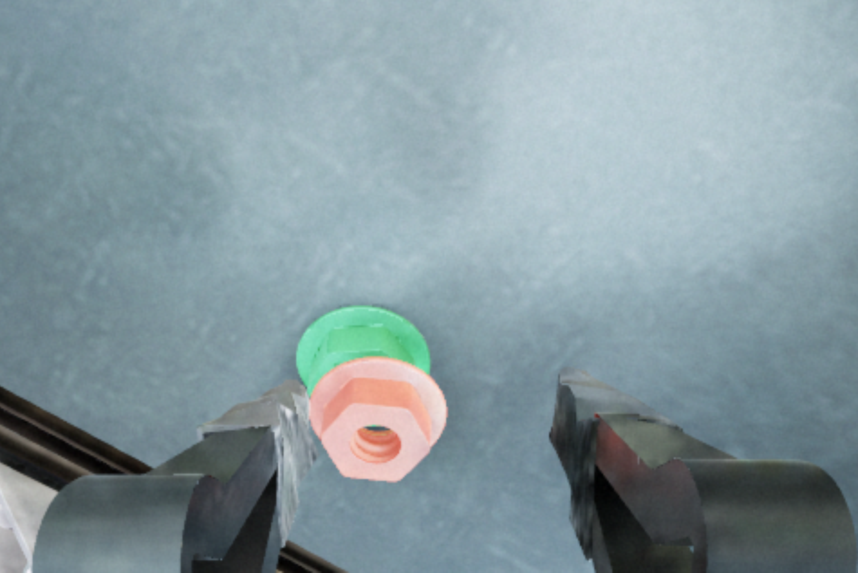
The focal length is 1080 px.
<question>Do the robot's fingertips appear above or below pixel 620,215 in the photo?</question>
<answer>Below</answer>
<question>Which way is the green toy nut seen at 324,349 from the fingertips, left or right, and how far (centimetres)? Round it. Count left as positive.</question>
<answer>3</answer>
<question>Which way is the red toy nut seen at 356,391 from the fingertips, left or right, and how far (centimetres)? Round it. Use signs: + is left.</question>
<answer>2</answer>
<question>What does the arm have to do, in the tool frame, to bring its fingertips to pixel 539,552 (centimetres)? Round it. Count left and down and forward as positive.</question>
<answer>(-3, 9, 8)</answer>
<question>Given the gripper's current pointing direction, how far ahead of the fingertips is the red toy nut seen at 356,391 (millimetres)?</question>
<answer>40</answer>
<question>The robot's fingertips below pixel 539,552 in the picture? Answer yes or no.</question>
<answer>No</answer>
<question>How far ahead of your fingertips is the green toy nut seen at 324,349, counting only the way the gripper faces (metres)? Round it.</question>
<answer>0.05</answer>
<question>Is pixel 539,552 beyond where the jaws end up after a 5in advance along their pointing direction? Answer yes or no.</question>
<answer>No</answer>
